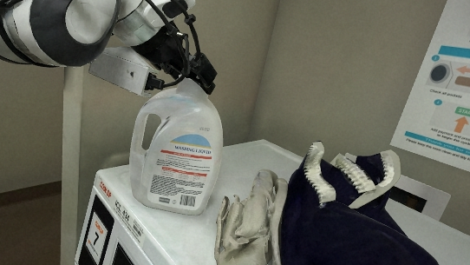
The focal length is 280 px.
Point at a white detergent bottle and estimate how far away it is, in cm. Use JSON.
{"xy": [163, 176], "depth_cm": 55.5}
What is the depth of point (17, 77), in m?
1.929
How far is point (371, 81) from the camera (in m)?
0.893
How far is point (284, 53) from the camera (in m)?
1.097
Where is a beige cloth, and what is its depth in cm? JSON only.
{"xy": [258, 232], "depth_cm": 49.0}
